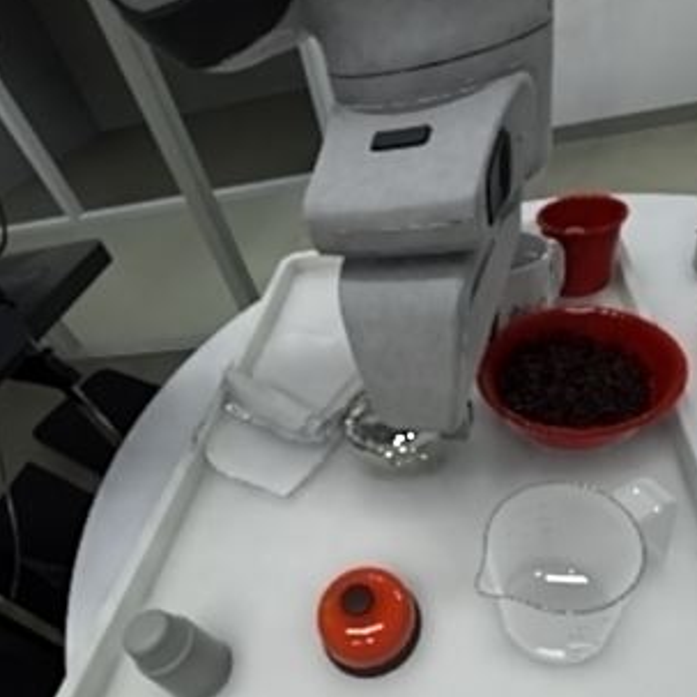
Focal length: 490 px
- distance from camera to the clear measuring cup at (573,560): 28.9 cm
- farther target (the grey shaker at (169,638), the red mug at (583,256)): the red mug
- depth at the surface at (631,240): 63.8 cm
